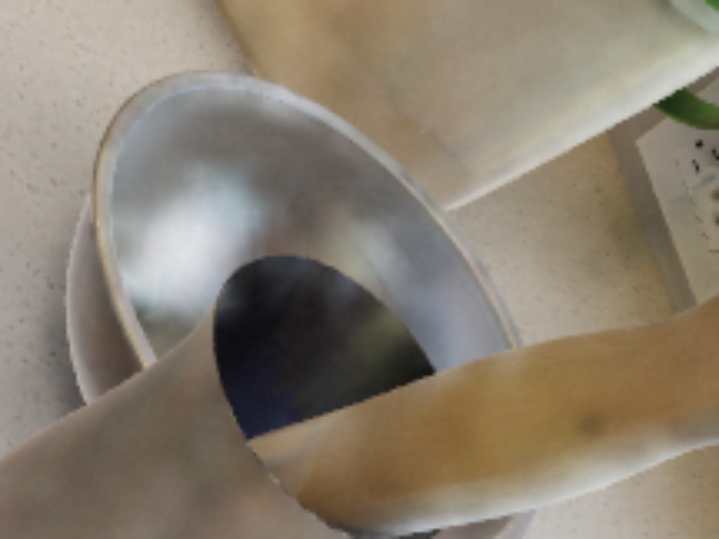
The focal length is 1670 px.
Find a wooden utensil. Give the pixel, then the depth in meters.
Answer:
(707,384), 0.349 meters

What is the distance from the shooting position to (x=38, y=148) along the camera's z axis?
2.063 feet

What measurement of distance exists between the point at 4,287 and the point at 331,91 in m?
0.209

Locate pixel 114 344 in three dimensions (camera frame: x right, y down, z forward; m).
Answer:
(-0.075, 0.023, 0.508)

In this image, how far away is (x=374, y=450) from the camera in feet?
1.278

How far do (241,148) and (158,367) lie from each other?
22.6 cm

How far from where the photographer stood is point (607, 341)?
1.207 ft

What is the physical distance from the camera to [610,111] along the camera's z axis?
0.688m

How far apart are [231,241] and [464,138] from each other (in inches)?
4.75

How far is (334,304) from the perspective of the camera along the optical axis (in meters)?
0.438

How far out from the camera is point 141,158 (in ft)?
1.952

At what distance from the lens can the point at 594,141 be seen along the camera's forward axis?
962 mm

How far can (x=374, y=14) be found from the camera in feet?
2.319

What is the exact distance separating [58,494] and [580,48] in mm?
327

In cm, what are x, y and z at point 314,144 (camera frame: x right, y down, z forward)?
(-1.7, -4.8, 63.8)
